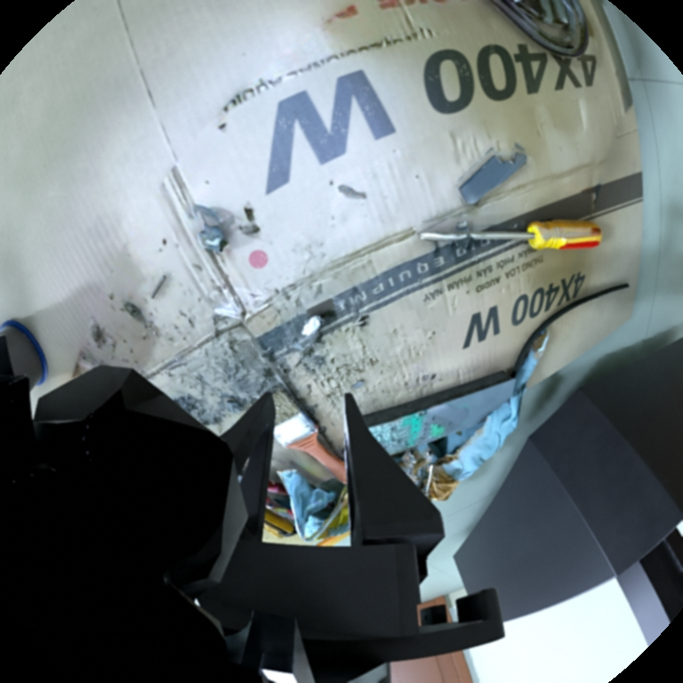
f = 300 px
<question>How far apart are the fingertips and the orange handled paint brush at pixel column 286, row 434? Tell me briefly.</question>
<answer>14.2cm away.</answer>
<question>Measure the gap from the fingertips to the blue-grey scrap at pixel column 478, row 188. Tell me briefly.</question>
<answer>Estimated at 18.0cm.</answer>
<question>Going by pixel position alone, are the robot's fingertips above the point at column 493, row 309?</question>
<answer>No.</answer>
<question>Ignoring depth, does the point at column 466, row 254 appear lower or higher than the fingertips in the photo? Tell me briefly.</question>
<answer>In the photo, the point at column 466, row 254 appears higher than the fingertips.</answer>
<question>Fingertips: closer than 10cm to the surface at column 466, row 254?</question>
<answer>no</answer>
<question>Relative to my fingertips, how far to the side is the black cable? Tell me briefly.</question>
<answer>19.9cm right to line up with the black cable.</answer>
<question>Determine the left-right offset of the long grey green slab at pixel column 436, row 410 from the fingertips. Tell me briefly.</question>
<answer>Probably 10.1cm right.</answer>
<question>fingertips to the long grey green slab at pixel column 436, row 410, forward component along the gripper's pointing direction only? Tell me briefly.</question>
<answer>About 7.9cm.</answer>
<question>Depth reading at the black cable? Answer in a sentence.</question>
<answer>I'd say 26.1cm.</answer>
